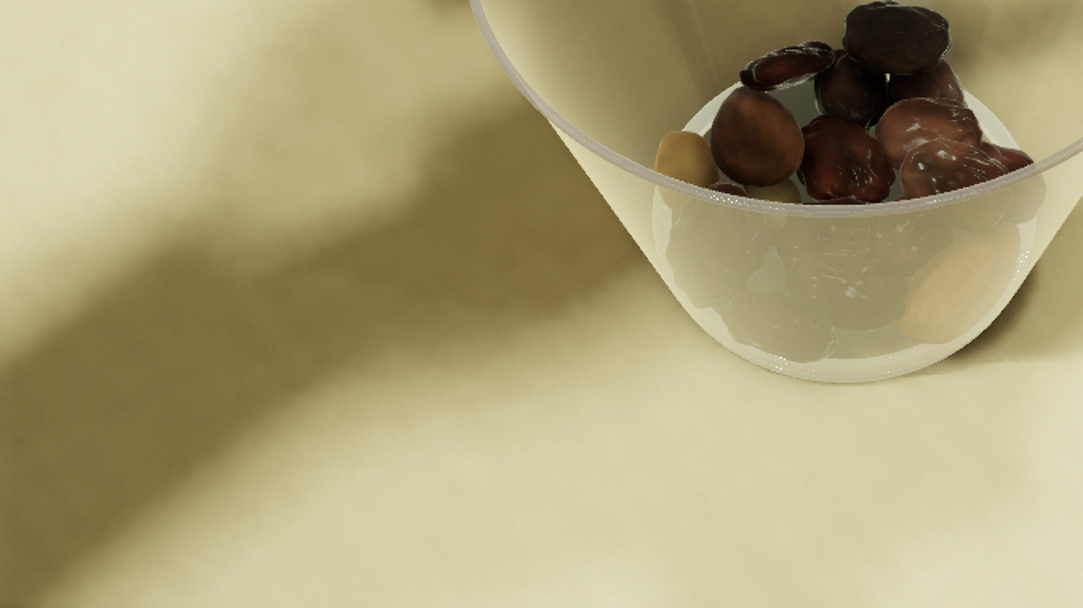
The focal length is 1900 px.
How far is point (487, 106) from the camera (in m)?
0.30
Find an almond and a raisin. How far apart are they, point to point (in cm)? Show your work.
Almond: at (749, 122), depth ≈ 27.3 cm
Raisin: at (885, 21), depth ≈ 27.5 cm
Difference in the image plane ≈ 2.5 cm
Depth difference = 27.5 − 27.3 = 0.2 cm
Distance = √(difference in the image plane² + depth difference²) = √(2.5² + 0.2²) = 2.5 cm
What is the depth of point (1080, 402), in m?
0.26
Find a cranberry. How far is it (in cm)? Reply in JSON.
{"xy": [837, 149], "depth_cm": 27.2}
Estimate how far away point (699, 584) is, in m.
0.25
